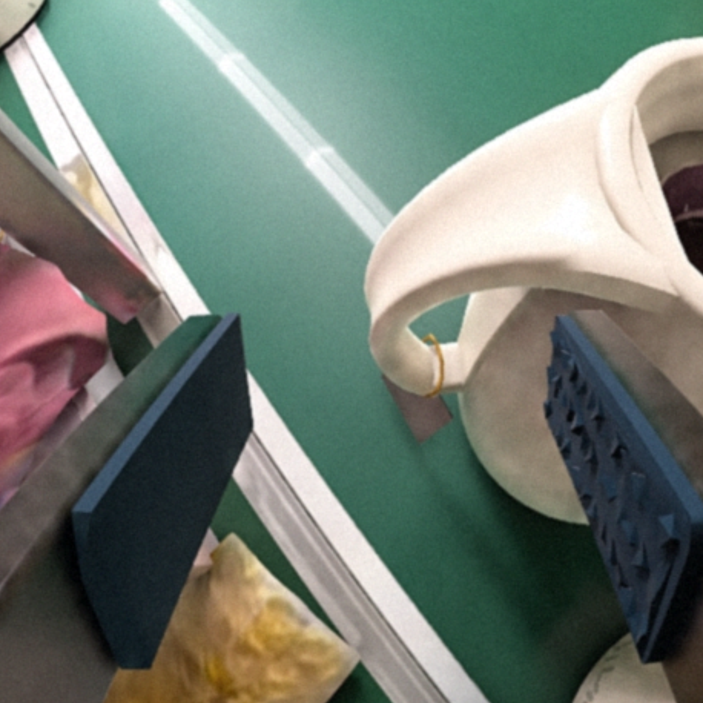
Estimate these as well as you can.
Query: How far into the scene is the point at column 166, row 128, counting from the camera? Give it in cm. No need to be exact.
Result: 40 centimeters
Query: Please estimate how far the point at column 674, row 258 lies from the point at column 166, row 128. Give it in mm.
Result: 378 millimeters
